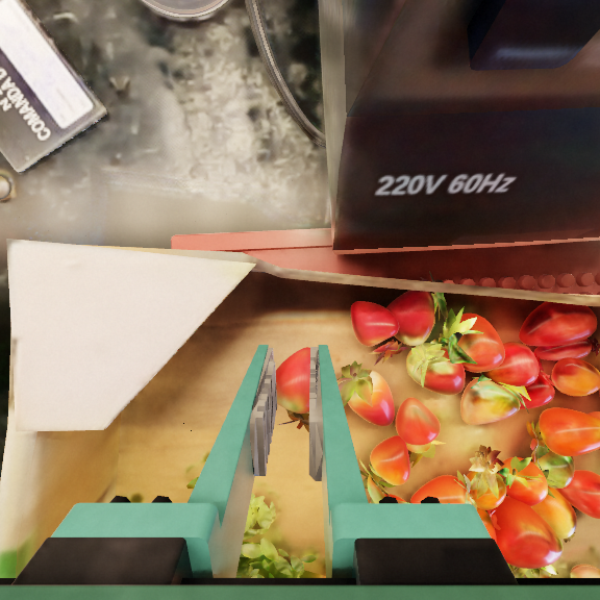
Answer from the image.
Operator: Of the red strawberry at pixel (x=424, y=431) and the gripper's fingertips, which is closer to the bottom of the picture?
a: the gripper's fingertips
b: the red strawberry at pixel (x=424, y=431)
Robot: b
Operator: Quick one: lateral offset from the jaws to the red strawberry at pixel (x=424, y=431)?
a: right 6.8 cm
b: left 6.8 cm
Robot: a
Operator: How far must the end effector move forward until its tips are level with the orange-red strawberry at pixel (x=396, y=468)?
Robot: 1.0 cm
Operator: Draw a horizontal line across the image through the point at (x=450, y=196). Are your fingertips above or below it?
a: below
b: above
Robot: a
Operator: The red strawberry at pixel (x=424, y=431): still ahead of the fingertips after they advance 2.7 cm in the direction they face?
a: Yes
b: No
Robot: b
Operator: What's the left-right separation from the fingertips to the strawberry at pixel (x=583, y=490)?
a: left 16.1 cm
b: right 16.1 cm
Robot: b
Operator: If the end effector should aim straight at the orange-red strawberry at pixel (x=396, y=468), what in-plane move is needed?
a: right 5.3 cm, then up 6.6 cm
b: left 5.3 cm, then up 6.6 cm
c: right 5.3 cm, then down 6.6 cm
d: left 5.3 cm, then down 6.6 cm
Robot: c
